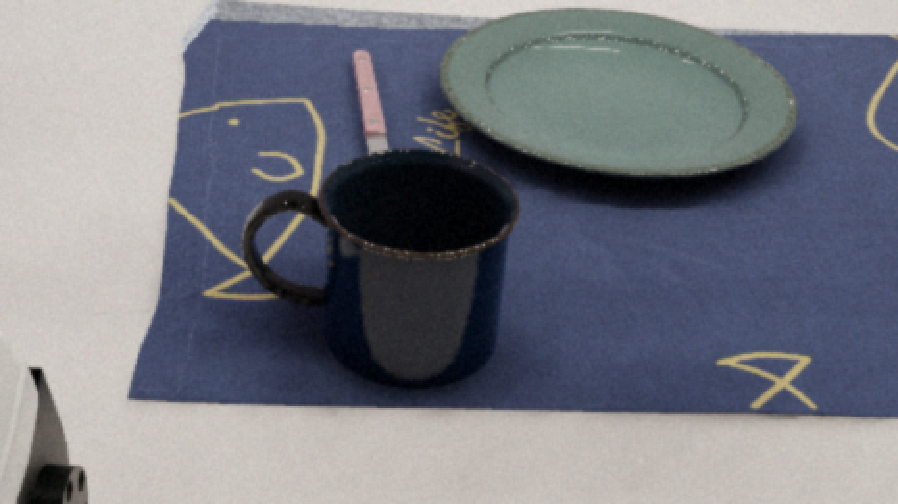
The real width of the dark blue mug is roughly 0.123 metres.
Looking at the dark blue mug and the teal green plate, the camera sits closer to the dark blue mug.
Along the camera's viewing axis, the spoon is 0.853 metres out.
